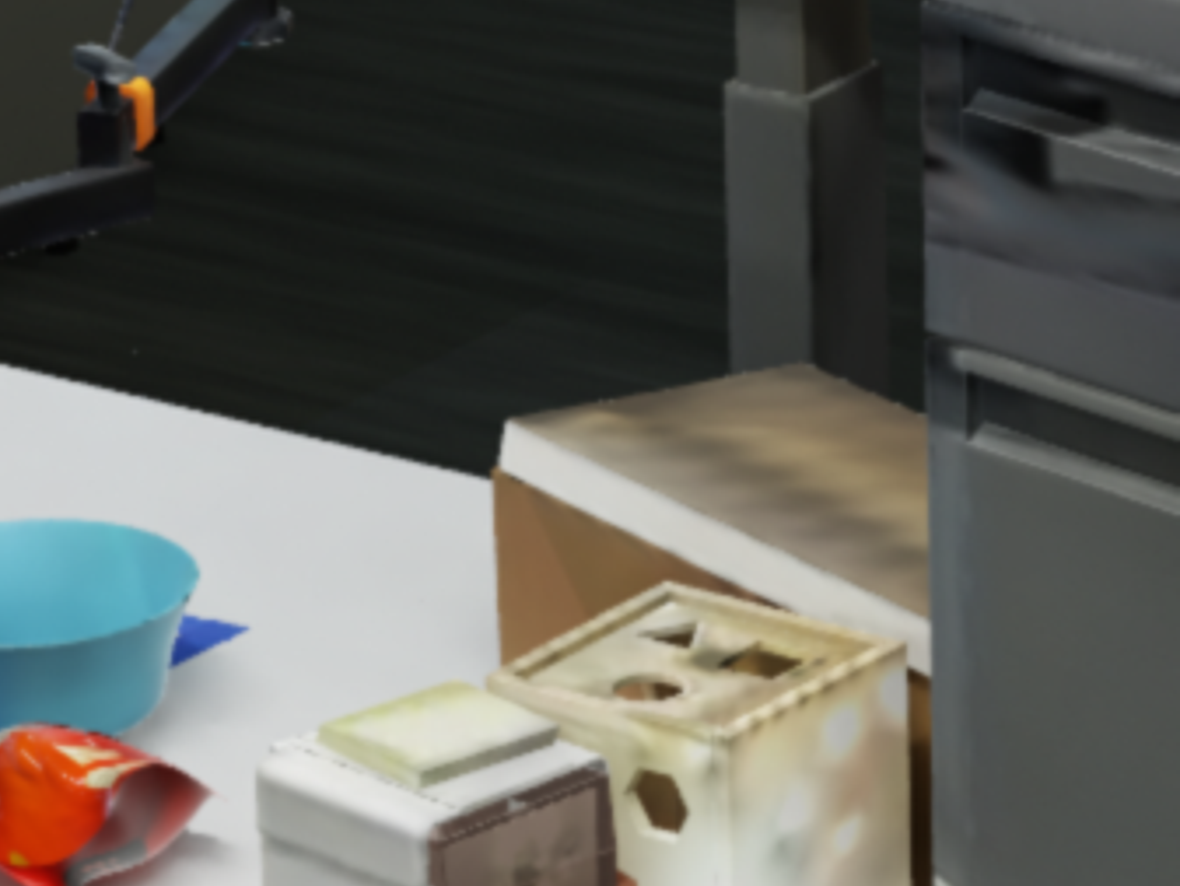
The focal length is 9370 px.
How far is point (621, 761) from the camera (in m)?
4.330
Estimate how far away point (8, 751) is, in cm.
448.9
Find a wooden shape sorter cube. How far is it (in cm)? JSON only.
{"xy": [821, 793], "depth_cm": 434.8}
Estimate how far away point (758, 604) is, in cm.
450.4
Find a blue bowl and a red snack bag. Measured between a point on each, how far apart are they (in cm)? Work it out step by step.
Blue bowl: at (64, 632), depth: about 478.5 cm
Red snack bag: at (131, 796), depth: about 446.8 cm
Difference across the image: about 8.4 cm
Depth difference = 478.5 - 446.8 = 31.7 cm
Total distance = sqrt(difference across the image^2 + depth difference^2) = sqrt(8.4^2 + 31.7^2) = 32.8 cm
